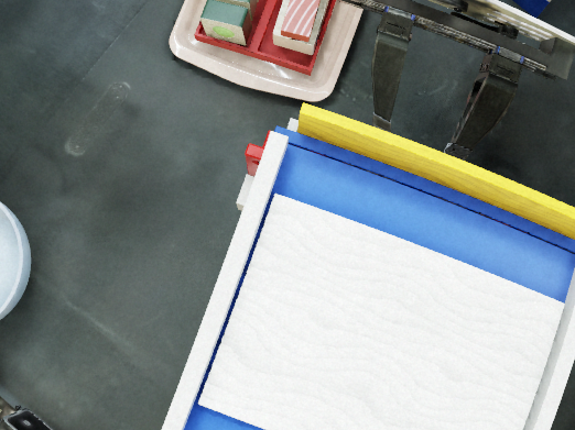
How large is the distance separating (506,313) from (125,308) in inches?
13.11

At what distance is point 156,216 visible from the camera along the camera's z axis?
0.527 meters

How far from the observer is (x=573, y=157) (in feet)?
1.794

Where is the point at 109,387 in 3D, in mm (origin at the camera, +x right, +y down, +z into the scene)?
(-146, 144, 502)

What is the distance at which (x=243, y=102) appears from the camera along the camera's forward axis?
0.546 metres

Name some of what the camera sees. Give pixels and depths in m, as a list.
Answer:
- white rectangular board (435, 415): 0.272 m
- yellow board (315, 123): 0.279 m

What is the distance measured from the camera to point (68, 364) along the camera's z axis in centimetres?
50.4

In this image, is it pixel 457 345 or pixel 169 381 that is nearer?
pixel 457 345

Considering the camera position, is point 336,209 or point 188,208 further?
point 188,208

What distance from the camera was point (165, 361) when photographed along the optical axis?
50.7 cm

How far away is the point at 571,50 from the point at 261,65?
0.273 m

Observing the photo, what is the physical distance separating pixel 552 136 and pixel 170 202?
346 mm

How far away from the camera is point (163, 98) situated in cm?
54.5

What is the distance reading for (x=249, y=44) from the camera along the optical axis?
549 mm

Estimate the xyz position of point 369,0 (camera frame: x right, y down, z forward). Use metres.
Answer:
(0.053, -0.130, 0.374)

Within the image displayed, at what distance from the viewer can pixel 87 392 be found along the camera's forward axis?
50.1 centimetres

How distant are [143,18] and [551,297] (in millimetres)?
430
